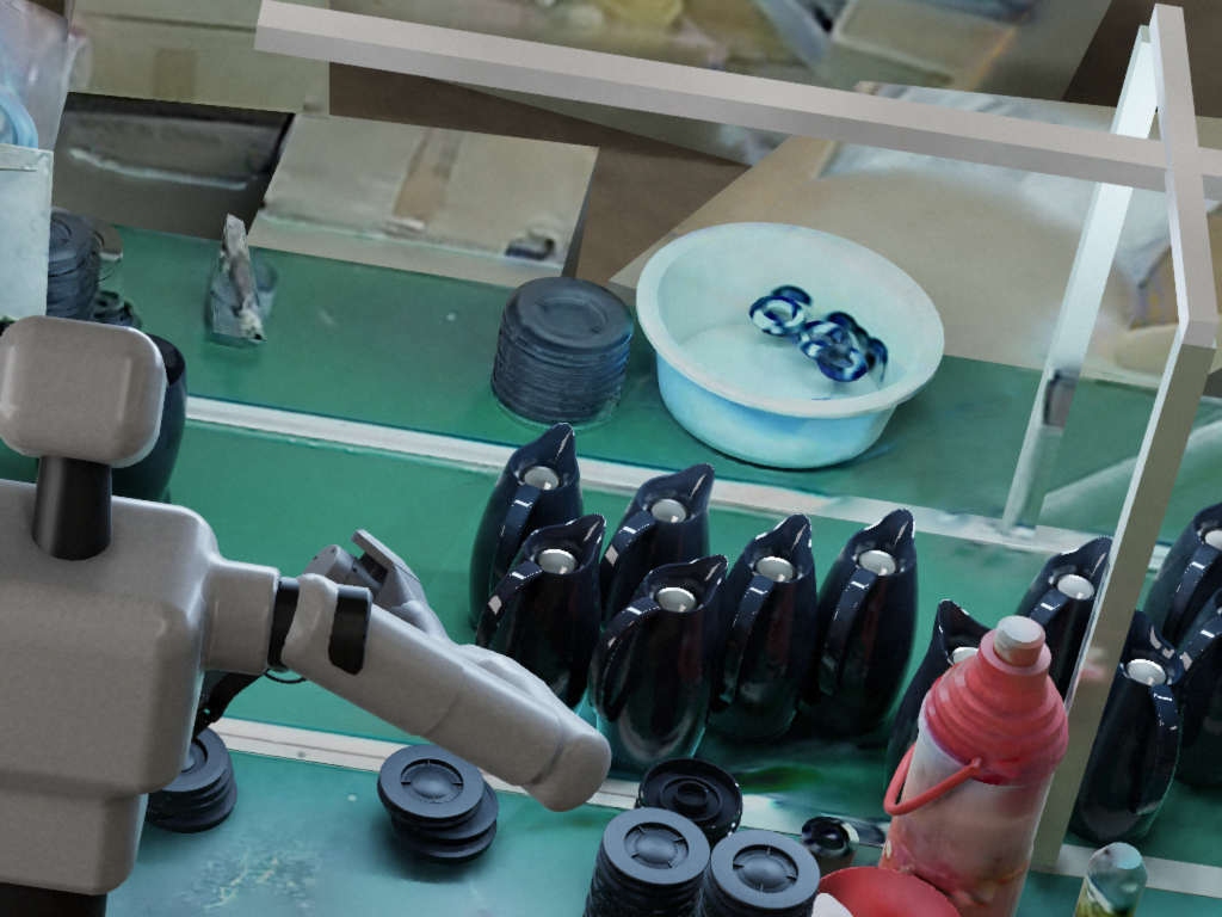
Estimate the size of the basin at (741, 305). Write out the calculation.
Real size ≈ 36.6 cm
Opposite edges: (651, 345), (943, 345)
Size in the image = 943 - 651 = 292 px
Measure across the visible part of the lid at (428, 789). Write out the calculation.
Real size ≈ 11.3 cm
Opposite edges: (381, 765), (476, 813)
Size in the image = √((476 - 381)² + (813 - 765)²) = 106 px
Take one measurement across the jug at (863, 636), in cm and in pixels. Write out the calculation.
Real size ≈ 25.5 cm
Opposite edges: (847, 735), (883, 517)
Size in the image = √((883 - 847)² + (735 - 517)²) = 221 px
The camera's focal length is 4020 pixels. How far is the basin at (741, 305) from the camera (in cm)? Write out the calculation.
Depth = focal length · real size / size in the image = 4020 · 36.6 / 292 = 503.9 cm
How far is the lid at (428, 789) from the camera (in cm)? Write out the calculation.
Depth = focal length · real size / size in the image = 4020 · 11.3 / 106 = 428.5 cm
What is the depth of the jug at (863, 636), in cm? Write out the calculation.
Depth = focal length · real size / size in the image = 4020 · 25.5 / 221 = 463.8 cm
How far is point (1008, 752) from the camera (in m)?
4.080
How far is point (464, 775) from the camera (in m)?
4.272
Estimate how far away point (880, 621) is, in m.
4.401
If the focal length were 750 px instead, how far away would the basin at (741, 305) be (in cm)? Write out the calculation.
Depth = focal length · real size / size in the image = 750 · 36.6 / 292 = 94.0 cm
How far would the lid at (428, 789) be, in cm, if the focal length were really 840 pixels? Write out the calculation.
Depth = focal length · real size / size in the image = 840 · 11.3 / 106 = 89.5 cm
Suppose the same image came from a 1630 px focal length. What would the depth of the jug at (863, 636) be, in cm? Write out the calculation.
Depth = focal length · real size / size in the image = 1630 · 25.5 / 221 = 188.1 cm
